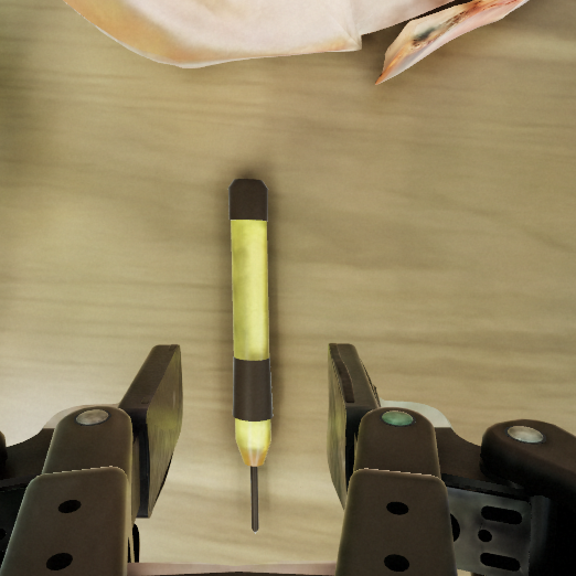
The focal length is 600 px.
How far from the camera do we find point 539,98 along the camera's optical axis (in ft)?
0.672

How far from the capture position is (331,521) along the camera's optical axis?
215 millimetres

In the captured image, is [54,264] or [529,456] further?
[54,264]

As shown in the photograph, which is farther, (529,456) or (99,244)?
(99,244)

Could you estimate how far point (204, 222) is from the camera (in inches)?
8.06

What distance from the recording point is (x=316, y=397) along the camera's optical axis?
21.1 cm

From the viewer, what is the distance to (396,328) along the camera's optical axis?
0.210 m

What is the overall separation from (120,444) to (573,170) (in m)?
0.182

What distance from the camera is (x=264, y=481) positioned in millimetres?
213

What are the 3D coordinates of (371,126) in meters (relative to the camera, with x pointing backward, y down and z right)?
(-0.204, -0.055, 0.028)

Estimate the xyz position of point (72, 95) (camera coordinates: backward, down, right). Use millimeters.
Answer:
(-200, -65, -73)

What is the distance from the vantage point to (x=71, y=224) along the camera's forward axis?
203 millimetres

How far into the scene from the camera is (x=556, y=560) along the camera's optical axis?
3.82 inches

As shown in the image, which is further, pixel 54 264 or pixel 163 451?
pixel 54 264

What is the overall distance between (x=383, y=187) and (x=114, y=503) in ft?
0.522

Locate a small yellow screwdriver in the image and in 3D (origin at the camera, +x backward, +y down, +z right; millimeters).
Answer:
(249, 195), at (-193, -30, -12)

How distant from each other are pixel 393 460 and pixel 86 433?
1.81 inches

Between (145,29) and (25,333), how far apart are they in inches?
4.51
